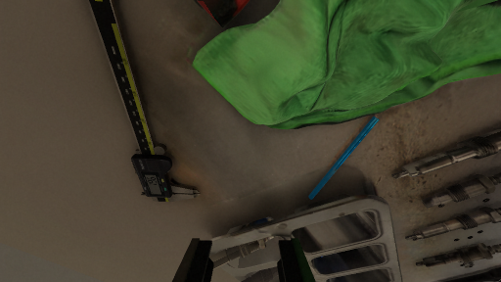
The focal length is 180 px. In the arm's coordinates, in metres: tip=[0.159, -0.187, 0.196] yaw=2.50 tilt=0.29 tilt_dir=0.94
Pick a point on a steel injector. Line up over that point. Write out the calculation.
Steel injector: pixel (461, 152)
Going straight down, the gripper lands at: (247, 152)
Gap right in the picture ~ 0.216 m
Gap up in the picture ~ 0.009 m
Picture right, in the arm's axes = (cos(yaw), sin(yaw)) = (cos(2.50), sin(2.50)) = (-0.801, 0.598)
Picture up, in the arm's axes = (-sin(yaw), cos(yaw)) = (-0.598, -0.801)
Move = gap right * picture right + gap up * picture up = 0.216 * (-0.801, 0.598) + 0.009 * (-0.598, -0.801) = (-0.178, 0.122) m
New position = tip + move = (0.159, -0.187) + (-0.178, 0.122) = (-0.019, -0.065) m
Length of the move = sqrt((-0.178)**2 + 0.122**2) = 0.216 m
Lined up before the move (within 0.02 m)? 0.216 >= 0.02, so no
